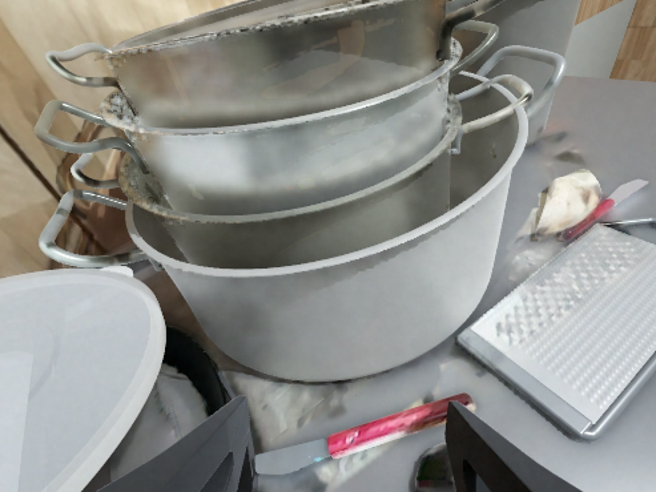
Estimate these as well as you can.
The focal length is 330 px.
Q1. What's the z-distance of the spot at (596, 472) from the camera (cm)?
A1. 21.2 centimetres

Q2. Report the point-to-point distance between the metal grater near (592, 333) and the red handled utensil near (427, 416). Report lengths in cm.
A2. 16.2 centimetres

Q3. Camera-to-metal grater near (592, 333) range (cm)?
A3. 27.3 centimetres

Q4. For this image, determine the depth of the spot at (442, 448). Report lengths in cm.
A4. 22.5 centimetres

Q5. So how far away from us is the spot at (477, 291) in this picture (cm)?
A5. 28.8 centimetres

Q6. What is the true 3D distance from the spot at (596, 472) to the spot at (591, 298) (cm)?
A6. 14.8 centimetres

